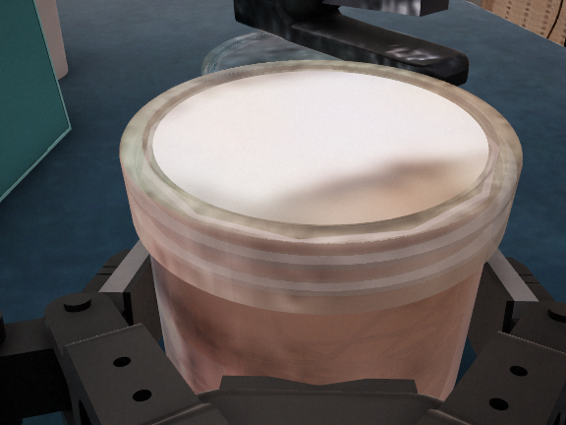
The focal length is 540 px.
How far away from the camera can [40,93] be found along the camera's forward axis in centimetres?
29.6

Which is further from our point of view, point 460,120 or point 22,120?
point 22,120

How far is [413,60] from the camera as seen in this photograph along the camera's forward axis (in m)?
0.192

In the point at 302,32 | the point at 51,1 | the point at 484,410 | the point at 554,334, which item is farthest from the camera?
the point at 51,1

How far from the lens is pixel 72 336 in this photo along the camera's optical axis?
3.79 inches

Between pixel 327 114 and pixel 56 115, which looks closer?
pixel 327 114

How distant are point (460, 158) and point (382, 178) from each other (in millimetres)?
18

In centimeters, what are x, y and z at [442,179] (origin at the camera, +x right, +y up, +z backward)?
(3.0, 0.6, -9.9)

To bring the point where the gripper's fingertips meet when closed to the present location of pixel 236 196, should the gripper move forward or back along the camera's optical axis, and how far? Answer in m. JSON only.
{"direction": "back", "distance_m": 0.057}

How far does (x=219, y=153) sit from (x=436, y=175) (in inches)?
1.66

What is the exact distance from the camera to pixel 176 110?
0.126 meters

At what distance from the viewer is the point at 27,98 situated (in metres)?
0.284

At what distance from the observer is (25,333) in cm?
10.6

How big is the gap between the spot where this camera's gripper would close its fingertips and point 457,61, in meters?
0.095

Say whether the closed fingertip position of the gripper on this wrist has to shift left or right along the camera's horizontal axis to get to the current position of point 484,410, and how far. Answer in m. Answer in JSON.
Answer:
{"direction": "right", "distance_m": 0.017}

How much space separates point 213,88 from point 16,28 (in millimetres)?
188

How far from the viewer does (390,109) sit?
0.125 meters

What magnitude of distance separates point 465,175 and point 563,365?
37 millimetres

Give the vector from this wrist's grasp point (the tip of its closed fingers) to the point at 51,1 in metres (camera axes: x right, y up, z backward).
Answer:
(-0.166, 0.157, -0.223)

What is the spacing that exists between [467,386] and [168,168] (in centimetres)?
6.4

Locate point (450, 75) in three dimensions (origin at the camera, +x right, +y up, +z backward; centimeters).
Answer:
(5.9, 4.8, -18.9)

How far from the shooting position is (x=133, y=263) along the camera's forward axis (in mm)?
127

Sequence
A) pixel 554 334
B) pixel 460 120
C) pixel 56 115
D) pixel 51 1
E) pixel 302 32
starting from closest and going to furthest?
pixel 554 334
pixel 460 120
pixel 302 32
pixel 56 115
pixel 51 1

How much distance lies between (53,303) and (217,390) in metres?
0.042

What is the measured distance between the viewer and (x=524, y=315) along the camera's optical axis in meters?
0.102

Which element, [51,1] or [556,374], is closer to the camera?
[556,374]

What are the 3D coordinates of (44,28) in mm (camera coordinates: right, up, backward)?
(-160, 124, -373)
